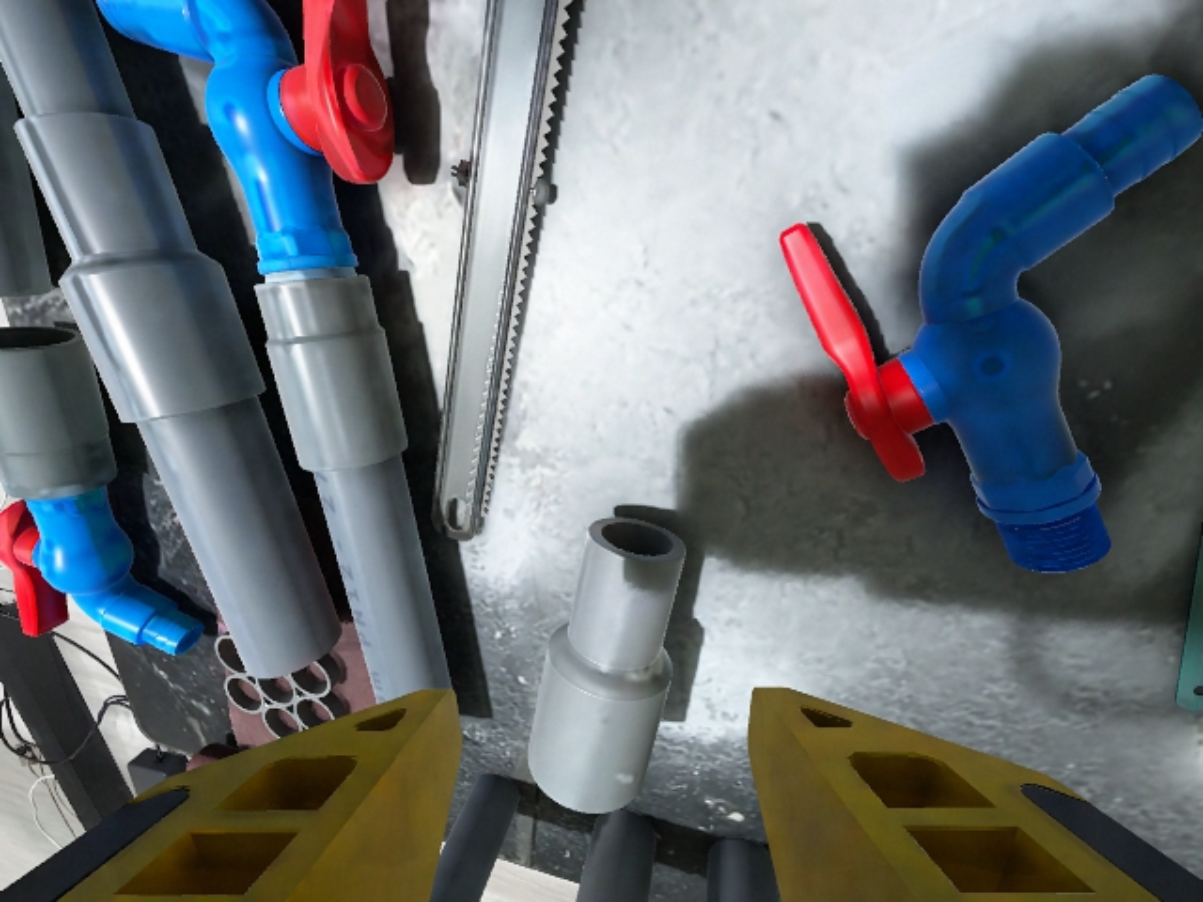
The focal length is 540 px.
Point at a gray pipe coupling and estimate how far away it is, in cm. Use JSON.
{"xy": [574, 752], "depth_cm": 16.2}
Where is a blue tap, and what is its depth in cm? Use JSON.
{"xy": [55, 557], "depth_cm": 21.3}
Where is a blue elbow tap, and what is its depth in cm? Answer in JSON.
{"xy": [978, 373], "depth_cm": 11.7}
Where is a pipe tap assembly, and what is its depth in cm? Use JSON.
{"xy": [335, 102], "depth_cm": 12.7}
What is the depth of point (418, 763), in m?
0.073
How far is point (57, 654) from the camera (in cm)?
77.6
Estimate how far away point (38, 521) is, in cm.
20.8
